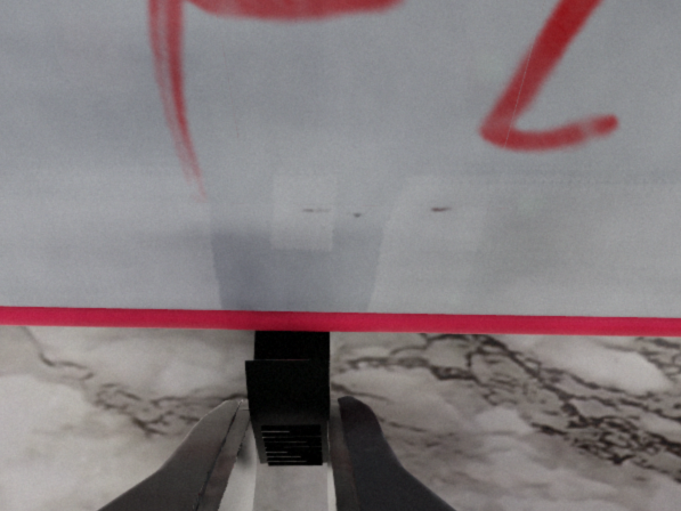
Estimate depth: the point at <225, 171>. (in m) 0.097 m
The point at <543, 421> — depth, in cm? 16.8 cm
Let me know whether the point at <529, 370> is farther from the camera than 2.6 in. yes
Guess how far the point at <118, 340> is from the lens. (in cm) 16.4 cm
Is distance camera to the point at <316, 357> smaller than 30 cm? yes
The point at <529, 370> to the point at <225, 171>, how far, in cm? 9.1 cm
